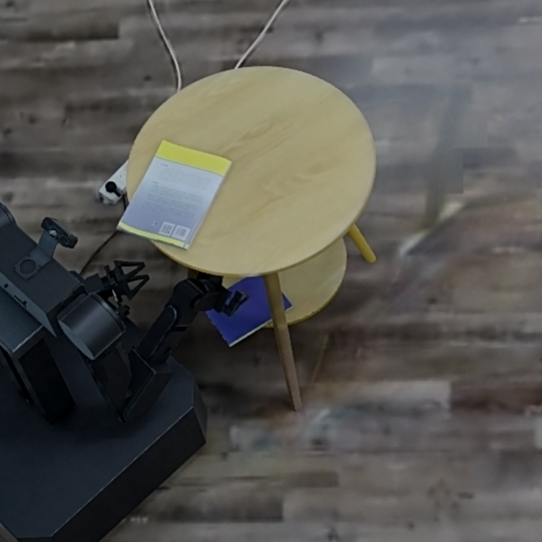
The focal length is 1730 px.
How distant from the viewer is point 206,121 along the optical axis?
4282 millimetres

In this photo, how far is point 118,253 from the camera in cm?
498.2

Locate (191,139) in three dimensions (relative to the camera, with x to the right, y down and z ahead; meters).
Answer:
(-0.194, -0.322, 4.259)

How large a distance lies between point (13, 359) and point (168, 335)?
37.9 cm

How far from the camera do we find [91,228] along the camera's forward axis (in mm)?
5039

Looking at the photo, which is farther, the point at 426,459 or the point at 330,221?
the point at 426,459

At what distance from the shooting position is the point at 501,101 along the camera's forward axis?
5.077m

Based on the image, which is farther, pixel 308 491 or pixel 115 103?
pixel 115 103

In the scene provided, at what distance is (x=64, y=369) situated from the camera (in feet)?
14.825

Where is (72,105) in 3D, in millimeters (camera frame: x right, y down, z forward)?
(-604, -503, 5282)

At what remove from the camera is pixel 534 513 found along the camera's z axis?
4.408 meters

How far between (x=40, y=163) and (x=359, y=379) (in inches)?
48.12

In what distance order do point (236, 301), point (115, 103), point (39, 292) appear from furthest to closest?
point (115, 103) > point (236, 301) > point (39, 292)

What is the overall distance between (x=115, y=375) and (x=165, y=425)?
0.951 feet

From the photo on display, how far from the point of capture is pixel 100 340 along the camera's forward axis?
398.8cm

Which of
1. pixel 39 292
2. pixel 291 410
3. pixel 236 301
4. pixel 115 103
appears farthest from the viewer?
pixel 115 103

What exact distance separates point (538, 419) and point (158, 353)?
1.033 m

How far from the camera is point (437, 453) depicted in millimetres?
4530

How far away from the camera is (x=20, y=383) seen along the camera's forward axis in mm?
4390

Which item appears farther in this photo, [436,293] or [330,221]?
[436,293]

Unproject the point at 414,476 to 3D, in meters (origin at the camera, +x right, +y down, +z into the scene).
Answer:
(0.372, 0.533, 4.505)

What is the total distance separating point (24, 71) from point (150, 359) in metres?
1.465

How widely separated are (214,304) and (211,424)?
19.14 inches
